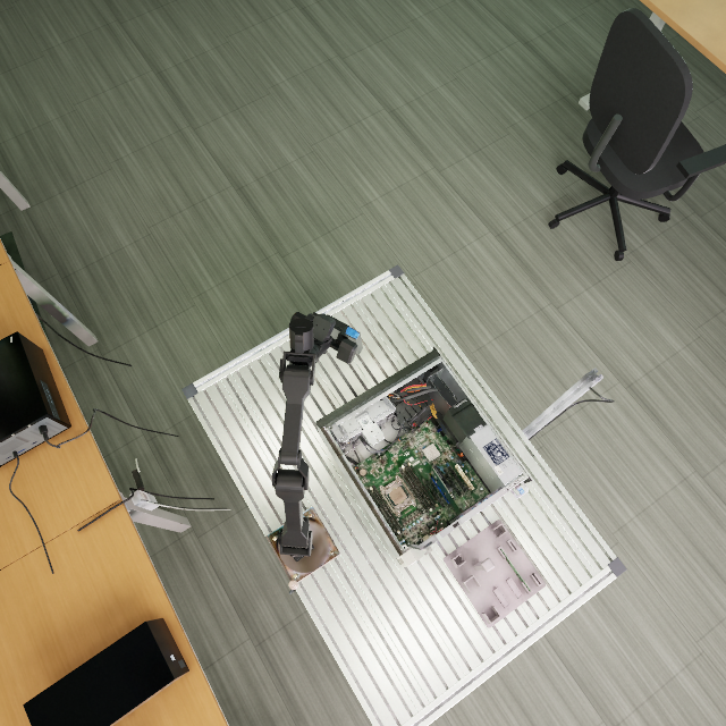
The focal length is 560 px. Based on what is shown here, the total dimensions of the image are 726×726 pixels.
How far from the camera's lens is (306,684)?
86.27 inches

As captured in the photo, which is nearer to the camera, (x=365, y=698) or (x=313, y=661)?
(x=365, y=698)

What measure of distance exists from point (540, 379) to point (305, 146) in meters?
1.808

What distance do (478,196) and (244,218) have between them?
1262mm

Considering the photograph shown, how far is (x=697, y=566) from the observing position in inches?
92.66

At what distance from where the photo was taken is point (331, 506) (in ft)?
5.461

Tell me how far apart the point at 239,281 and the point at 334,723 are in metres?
1.990

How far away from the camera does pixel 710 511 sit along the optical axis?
95.88 inches

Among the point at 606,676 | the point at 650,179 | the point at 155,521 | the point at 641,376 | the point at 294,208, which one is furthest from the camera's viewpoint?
the point at 294,208

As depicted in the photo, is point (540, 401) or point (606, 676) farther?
point (540, 401)

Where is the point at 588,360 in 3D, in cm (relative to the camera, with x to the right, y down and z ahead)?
(108.4, -1.4, 268.4)

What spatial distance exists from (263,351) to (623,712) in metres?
1.960

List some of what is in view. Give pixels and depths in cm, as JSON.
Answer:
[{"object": "parts holder tray", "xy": [480, 580], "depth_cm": 158.8}, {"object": "black box", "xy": [133, 661], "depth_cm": 142.7}]

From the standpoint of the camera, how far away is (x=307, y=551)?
1.526 meters

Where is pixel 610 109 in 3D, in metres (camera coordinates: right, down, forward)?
(1.034, -1.057, 2.325)

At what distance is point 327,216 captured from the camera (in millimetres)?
2971

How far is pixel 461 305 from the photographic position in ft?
9.138

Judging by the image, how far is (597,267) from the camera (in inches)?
112.90
